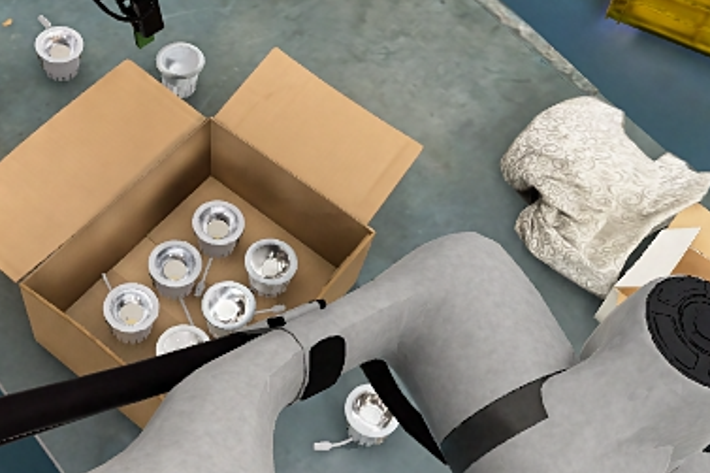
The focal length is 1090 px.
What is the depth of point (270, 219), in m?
1.446
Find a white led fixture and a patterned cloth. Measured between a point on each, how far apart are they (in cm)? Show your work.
White led fixture: pixel (129, 306), depth: about 131.4 cm
Patterned cloth: pixel (571, 215), depth: about 143.8 cm
Difference in the image plane: about 57.5 cm
Depth difference = 143.8 - 131.4 = 12.4 cm
Total distance = sqrt(difference in the image plane^2 + depth difference^2) = sqrt(57.5^2 + 12.4^2) = 58.8 cm
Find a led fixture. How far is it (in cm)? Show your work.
Pixel: (268, 264)
Edges: (271, 239), (271, 295)
Apparent span = 295 - 239 = 56 px
Real span: about 7.0 cm
Distance from the camera = focal length * real span / apparent span = 1090 * 7.0 / 56 = 136.2 cm
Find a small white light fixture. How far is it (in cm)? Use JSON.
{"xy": [185, 65], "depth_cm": 153.1}
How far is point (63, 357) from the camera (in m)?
1.293
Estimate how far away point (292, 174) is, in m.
1.327
